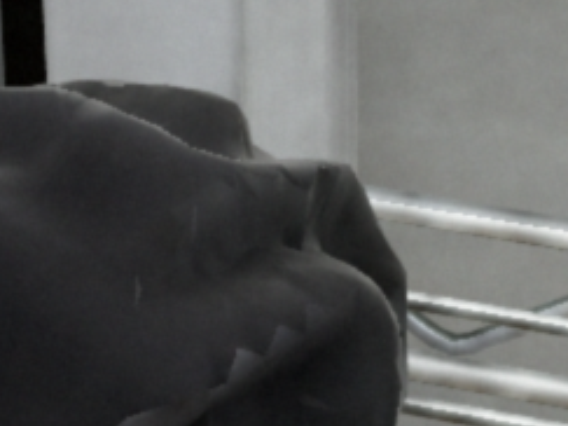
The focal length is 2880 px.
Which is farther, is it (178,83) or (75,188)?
(178,83)

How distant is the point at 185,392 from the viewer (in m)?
0.323

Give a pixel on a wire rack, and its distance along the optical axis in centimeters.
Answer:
(508,324), 42.4 centimeters

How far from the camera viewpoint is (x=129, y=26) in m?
0.560

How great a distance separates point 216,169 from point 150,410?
1.73 inches

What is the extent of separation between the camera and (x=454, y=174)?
566 mm

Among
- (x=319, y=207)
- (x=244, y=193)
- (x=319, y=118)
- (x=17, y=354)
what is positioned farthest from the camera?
(x=319, y=118)

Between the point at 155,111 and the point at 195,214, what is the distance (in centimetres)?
5.0

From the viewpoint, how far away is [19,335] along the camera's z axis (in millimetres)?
327

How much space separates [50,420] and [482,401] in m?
0.275

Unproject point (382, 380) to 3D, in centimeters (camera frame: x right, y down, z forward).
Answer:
(1.2, 2.1, 35.4)

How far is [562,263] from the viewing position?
0.567m

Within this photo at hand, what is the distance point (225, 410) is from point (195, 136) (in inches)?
2.34

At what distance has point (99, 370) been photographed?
0.326 meters

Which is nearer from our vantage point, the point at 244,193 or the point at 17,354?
the point at 17,354

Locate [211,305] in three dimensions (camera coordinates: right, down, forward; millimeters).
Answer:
(-9, 11, 340)

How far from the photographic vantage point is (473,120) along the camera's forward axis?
0.560 meters

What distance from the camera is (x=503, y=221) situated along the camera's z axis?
17.76 inches
